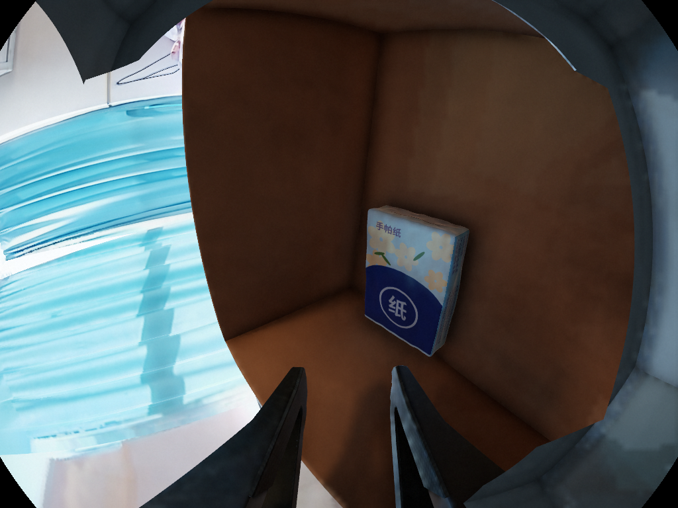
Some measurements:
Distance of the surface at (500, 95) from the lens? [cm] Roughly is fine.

9 centimetres

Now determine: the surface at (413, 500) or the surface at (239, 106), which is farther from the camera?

the surface at (239, 106)

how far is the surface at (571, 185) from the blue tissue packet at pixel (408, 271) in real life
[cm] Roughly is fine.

9 centimetres

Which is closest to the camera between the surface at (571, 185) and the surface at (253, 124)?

the surface at (571, 185)

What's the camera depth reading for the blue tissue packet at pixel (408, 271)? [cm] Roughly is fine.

14 centimetres

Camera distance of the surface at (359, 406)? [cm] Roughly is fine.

13 centimetres

